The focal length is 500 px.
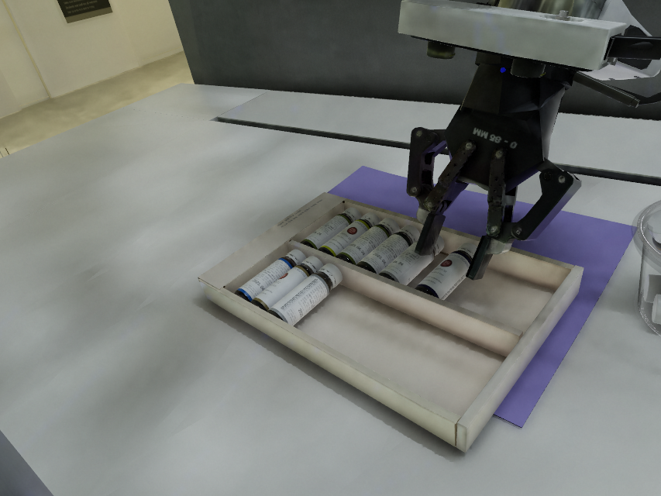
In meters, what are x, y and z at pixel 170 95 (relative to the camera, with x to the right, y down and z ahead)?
(-0.377, -0.359, 1.169)

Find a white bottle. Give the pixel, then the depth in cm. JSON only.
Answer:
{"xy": [432, 283], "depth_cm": 41.1}

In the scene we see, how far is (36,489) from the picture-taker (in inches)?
13.52

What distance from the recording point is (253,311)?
0.419m

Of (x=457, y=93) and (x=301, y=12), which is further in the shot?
(x=301, y=12)

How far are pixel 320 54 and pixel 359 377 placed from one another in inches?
30.52

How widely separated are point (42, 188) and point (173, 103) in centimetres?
39.2

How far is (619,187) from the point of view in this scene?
53.3 cm

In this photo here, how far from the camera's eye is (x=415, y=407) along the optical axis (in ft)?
1.048

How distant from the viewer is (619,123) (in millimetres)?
656

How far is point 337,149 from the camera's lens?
74.1cm

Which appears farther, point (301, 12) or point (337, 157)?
point (301, 12)

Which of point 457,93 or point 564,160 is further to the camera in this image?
point 457,93

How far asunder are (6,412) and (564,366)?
44.0 cm

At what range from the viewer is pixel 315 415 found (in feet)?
1.167

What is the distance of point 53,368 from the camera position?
44.3cm

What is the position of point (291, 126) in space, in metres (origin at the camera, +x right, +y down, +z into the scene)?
(-0.067, -0.209, 0.855)

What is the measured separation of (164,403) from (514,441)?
257 mm
